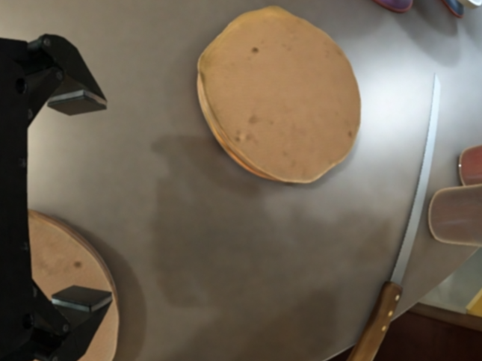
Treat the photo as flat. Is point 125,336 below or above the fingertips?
Below.
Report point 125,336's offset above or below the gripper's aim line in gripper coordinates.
Down 11.5 centimetres.
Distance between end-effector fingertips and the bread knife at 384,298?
31.1 centimetres.
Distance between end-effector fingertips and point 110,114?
8.3 centimetres.
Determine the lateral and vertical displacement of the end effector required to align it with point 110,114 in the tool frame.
Left 2.4 centimetres, then up 6.6 centimetres.
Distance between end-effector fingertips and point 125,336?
12.5 centimetres.
